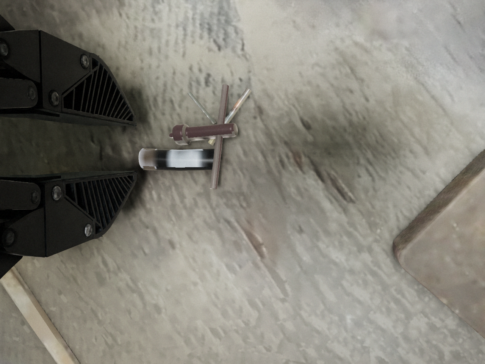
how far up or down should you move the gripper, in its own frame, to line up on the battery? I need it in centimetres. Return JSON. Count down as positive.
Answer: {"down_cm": -0.2}
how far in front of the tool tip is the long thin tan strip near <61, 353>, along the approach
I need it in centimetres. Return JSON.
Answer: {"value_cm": 2.2}
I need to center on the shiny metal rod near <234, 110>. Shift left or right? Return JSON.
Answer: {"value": "right"}
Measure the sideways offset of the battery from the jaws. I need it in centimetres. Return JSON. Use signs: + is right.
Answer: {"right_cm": 1.7}
